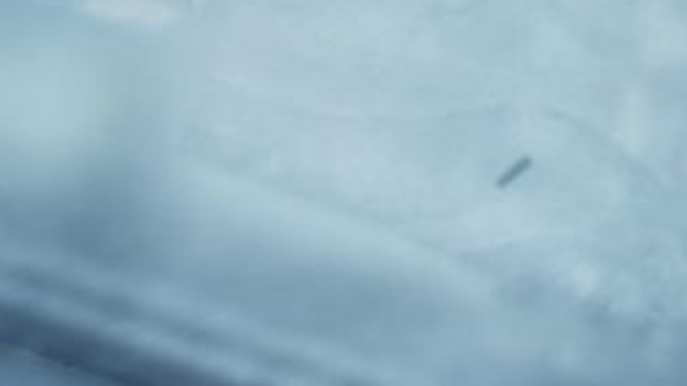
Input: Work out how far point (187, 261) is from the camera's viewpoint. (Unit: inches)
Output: Depth: 10.1 in.
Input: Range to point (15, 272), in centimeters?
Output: Its depth is about 26.3 cm.
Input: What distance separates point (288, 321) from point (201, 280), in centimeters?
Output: Best guess: 1.8 cm.
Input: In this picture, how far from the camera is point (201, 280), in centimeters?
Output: Estimated at 25.6 cm.
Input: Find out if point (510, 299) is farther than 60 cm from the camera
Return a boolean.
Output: false
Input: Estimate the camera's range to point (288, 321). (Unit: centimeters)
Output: The camera is 25.4 cm from point (288, 321).
